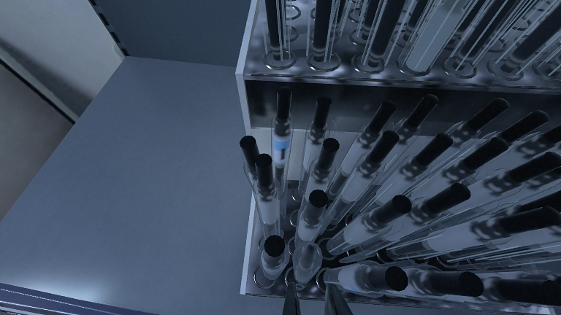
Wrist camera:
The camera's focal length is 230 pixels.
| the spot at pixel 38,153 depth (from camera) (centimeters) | 60.3 |
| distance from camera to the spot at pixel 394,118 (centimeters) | 11.6 |
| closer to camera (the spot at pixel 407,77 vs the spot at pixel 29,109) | spot at pixel 407,77 |
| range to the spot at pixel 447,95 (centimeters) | 10.2 |
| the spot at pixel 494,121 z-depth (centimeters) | 11.4 |
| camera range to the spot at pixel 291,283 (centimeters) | 10.7 |
